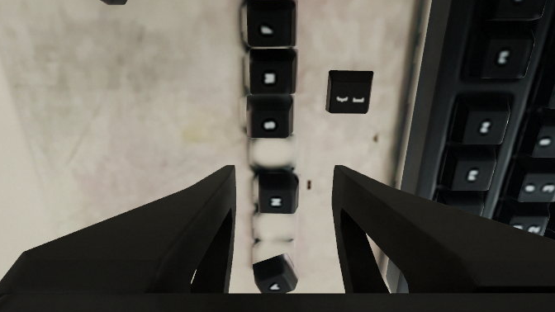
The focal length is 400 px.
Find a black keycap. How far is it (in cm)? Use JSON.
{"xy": [357, 88], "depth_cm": 15.1}
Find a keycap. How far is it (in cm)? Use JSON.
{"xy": [282, 278], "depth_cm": 18.6}
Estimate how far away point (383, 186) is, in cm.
9.0
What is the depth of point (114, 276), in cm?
4.6
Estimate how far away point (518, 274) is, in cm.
4.7
